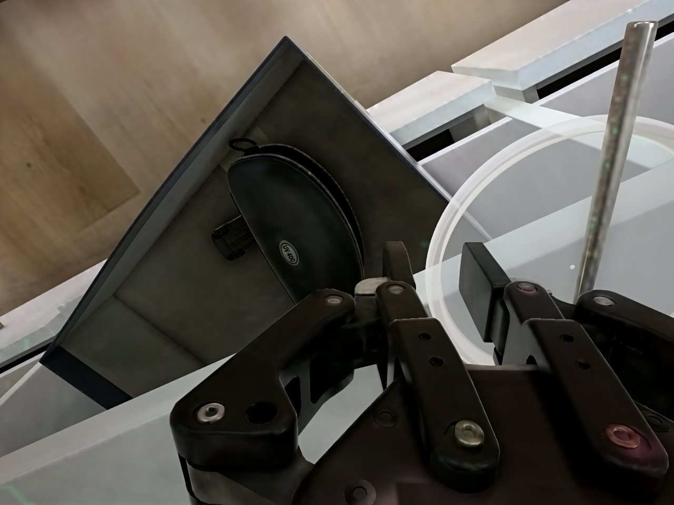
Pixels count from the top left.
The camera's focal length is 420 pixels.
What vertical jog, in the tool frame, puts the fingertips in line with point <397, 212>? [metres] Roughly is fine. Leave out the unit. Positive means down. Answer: 0.05
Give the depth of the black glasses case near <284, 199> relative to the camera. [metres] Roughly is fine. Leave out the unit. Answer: 0.31
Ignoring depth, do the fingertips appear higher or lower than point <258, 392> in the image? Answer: higher
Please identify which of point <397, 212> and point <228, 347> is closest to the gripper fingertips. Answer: point <397, 212>
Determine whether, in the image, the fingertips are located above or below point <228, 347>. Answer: above
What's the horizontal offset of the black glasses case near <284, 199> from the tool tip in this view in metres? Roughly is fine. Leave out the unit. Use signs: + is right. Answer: -0.08
